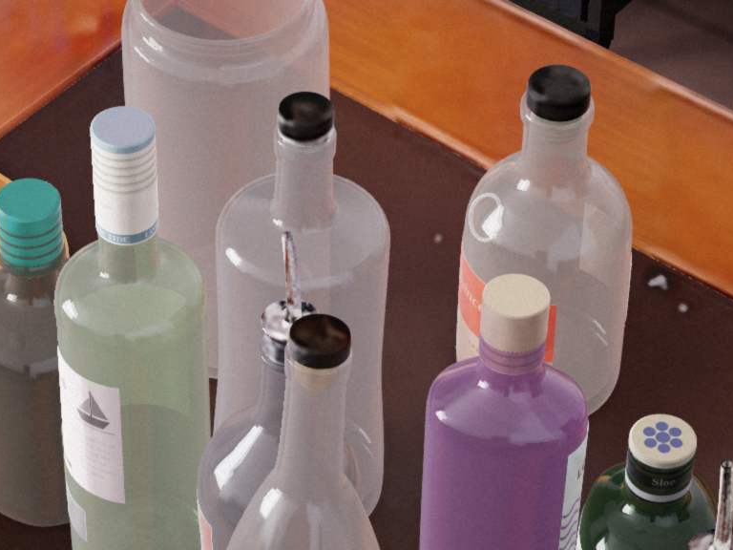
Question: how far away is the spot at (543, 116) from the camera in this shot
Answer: around 4.3 ft

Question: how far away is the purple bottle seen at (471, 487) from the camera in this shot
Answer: around 4.1 ft

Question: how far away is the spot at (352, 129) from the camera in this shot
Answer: around 5.4 ft

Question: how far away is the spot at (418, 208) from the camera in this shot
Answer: around 5.2 ft

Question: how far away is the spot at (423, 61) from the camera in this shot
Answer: around 5.5 ft

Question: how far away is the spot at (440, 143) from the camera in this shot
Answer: around 5.3 ft

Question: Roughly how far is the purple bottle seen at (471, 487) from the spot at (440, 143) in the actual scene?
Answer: around 1.4 ft

